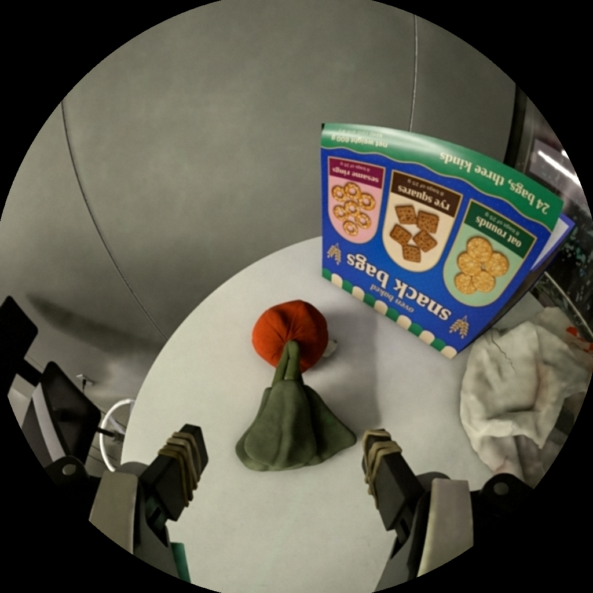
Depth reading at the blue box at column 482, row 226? Approximately 4.7 inches.
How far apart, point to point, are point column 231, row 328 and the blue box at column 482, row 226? Approximately 11.6 inches.
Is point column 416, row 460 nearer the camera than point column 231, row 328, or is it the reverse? Point column 416, row 460.
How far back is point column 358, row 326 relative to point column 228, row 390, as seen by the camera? Approximately 2.4 inches.
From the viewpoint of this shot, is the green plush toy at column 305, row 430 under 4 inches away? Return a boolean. False
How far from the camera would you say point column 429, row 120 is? Approximately 17.9 inches.
